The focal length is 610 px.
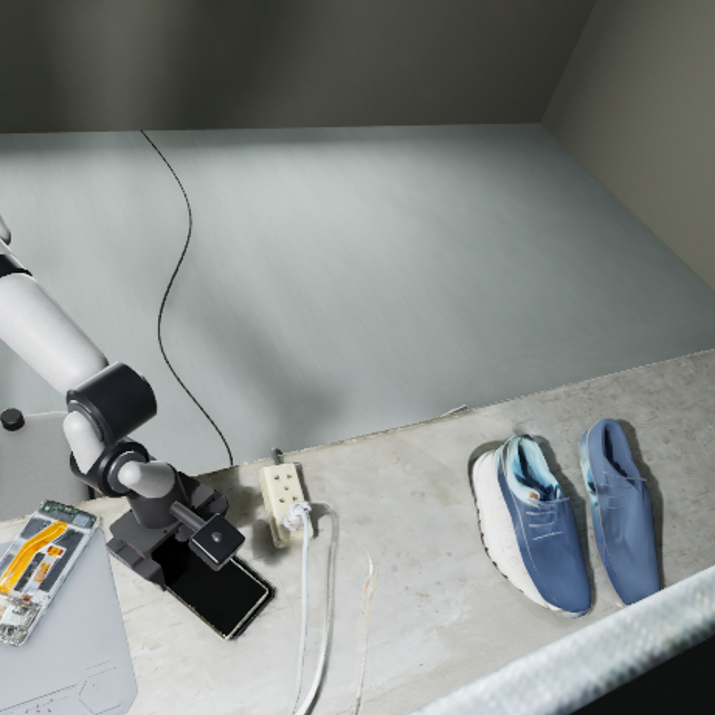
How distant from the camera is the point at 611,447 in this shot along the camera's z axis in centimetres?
99.2

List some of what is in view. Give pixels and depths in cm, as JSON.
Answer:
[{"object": "blue sneaker", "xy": [528, 486], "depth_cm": 85.8}, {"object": "open phone", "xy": [5, 610], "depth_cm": 65.4}]

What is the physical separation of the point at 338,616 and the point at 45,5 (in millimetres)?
2100

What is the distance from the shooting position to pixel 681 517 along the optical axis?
961mm

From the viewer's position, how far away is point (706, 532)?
3.118 feet

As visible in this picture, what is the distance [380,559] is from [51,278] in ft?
4.692

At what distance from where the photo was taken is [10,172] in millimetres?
2055

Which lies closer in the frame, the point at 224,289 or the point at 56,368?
the point at 56,368

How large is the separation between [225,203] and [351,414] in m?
0.979

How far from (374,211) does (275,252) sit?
0.492 m

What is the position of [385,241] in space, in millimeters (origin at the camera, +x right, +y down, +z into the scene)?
(103, -422, 2260)

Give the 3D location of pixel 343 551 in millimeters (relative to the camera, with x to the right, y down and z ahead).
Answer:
(-19, 261, 796)

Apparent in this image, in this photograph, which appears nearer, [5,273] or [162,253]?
[5,273]

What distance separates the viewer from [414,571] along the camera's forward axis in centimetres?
79.8

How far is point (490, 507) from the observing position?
89.4 centimetres

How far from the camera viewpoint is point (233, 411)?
63.08 inches

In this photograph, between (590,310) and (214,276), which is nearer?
(214,276)

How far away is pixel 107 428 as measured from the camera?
0.541m
